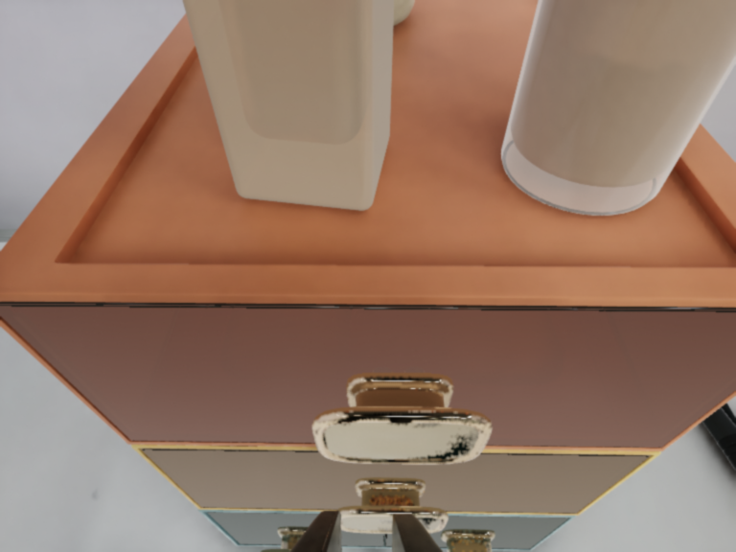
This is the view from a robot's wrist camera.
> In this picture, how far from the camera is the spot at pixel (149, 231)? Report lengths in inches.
3.9in
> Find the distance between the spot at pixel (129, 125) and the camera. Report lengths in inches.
4.8in
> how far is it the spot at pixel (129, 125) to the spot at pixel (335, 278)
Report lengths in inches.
3.2in
